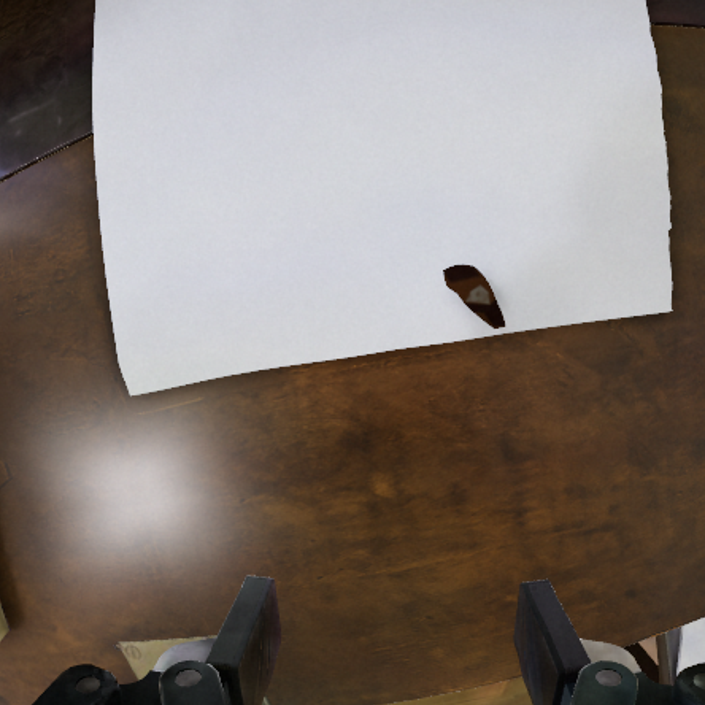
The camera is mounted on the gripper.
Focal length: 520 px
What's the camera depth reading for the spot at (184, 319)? About 0.221 m
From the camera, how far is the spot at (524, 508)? About 0.226 m
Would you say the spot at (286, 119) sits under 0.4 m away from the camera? Yes
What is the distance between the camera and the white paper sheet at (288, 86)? About 0.210 m
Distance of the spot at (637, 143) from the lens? About 0.202 m
